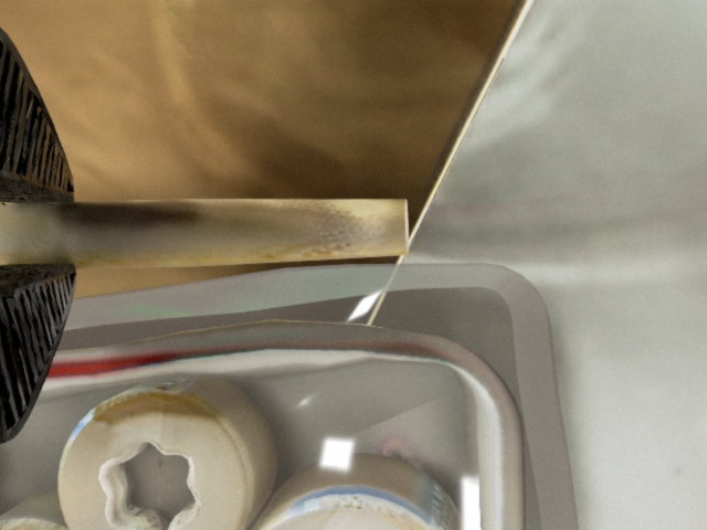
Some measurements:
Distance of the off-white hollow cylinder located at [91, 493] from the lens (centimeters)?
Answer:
~25.0 centimeters
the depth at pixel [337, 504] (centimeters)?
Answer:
~23.8 centimeters
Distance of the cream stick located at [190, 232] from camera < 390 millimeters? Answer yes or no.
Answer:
yes
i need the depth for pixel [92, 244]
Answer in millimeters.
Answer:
~188 millimeters
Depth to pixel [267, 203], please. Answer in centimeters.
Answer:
~18.7 centimeters
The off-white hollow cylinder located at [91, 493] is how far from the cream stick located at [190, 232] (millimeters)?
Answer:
~103 millimeters
